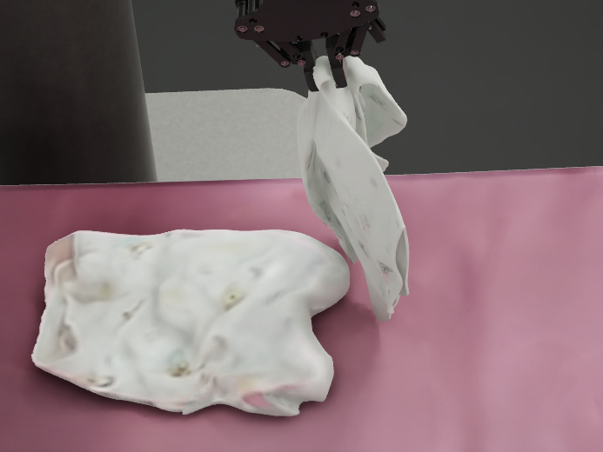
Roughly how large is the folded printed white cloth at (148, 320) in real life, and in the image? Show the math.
Actual span ≈ 20.0 cm
Endpoints: (40, 318), (311, 323)
Span in pixels = √((311 - 40)² + (323 - 318)²) = 271 px
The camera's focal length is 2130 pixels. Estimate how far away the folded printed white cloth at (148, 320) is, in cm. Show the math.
Depth = focal length × actual span / span in pixels = 2130 × 20.0 / 271 = 157.2 cm
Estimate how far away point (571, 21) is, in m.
2.715
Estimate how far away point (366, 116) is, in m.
1.493
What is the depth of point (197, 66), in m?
2.701
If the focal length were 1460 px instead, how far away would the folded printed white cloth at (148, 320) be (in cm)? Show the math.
Depth = focal length × actual span / span in pixels = 1460 × 20.0 / 271 = 107.7 cm
